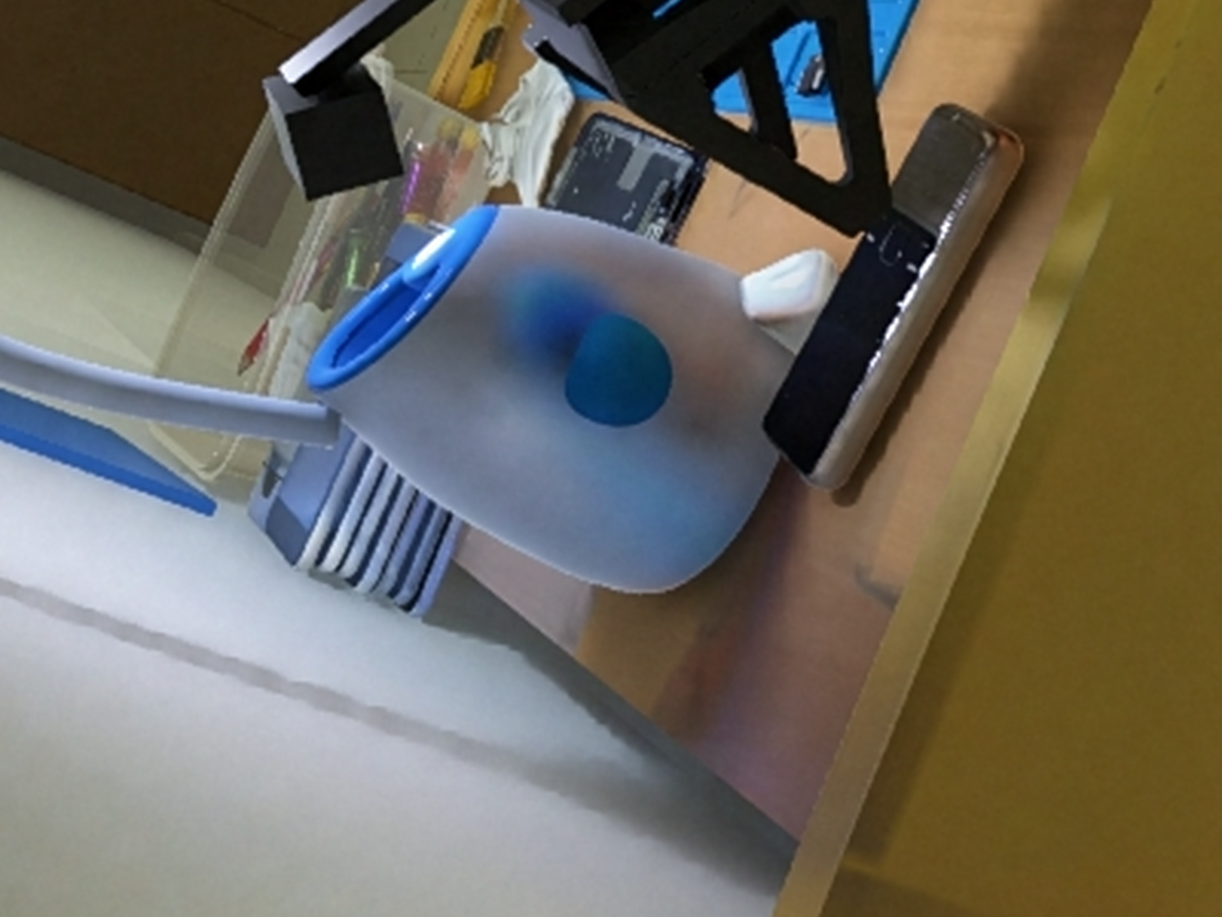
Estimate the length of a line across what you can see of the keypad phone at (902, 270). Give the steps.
Real span ≈ 10.8 cm
Endpoints: (794, 468), (985, 119)
Apparent span = √((985 − 794)² + (468 − 119)²) = 398 px
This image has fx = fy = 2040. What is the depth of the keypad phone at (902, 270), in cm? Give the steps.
Depth = focal length × real span ÷ apparent span = 2040 × 10.8 ÷ 398 = 55.4 cm
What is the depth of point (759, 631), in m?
0.563
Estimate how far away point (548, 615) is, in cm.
68.3
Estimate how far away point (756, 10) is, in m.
0.470
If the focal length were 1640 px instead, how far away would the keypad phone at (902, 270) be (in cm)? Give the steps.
Depth = focal length × real span ÷ apparent span = 1640 × 10.8 ÷ 398 = 44.5 cm
